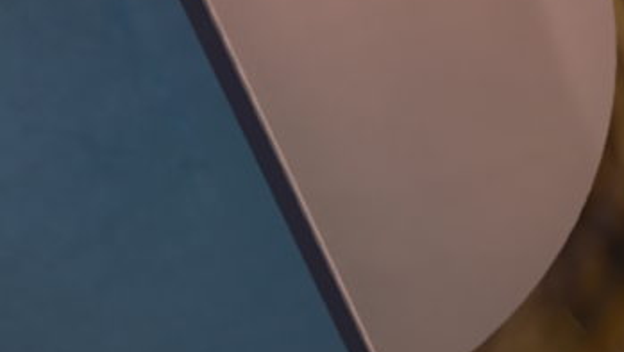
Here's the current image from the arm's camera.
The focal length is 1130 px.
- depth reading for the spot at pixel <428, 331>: 13 centimeters
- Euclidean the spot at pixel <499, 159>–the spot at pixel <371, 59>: 2 centimeters
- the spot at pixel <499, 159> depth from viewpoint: 13 centimeters
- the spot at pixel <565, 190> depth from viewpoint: 13 centimeters
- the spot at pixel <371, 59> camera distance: 12 centimeters
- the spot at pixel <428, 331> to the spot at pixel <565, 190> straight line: 2 centimeters
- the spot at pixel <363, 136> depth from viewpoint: 12 centimeters
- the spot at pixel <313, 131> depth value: 12 centimeters
